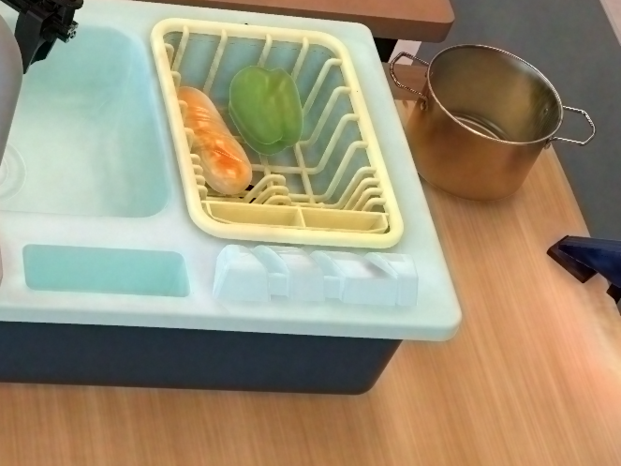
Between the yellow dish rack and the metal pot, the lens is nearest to the yellow dish rack.
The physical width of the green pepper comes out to 45 millimeters.
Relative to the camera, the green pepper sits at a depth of 1146 millimeters.
